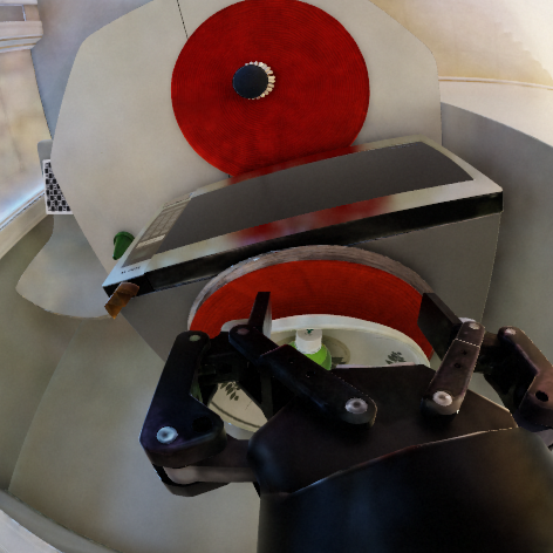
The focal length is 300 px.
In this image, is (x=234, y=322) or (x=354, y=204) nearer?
(x=234, y=322)

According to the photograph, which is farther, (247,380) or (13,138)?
(13,138)

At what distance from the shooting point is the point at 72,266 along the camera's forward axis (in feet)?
2.898

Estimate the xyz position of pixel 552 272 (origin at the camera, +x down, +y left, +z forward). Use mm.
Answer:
(-3, -336, 250)

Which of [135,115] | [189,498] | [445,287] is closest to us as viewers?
[445,287]

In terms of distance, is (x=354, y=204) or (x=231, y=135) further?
(x=231, y=135)

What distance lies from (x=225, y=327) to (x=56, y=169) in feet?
2.439

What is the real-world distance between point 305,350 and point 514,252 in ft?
1.101

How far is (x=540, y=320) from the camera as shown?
281 millimetres

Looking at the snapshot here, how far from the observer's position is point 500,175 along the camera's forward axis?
329 mm

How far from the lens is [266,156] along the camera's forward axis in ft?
1.805

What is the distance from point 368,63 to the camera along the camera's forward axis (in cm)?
42.1

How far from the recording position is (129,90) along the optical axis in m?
0.463

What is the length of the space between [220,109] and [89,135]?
12.35 inches

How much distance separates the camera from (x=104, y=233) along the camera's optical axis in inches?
26.91

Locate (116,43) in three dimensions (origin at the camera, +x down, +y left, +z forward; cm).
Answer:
(-45.0, 32.5, 39.6)

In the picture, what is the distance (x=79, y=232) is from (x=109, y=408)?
0.649 meters

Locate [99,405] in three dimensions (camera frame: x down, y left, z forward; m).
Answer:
(0.423, 0.588, 0.792)

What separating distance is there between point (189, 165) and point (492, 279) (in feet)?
2.034

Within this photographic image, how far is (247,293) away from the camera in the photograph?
347 mm

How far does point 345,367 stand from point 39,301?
1.090 m

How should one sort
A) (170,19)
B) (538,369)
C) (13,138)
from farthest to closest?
1. (13,138)
2. (170,19)
3. (538,369)

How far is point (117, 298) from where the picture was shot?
0.358 meters
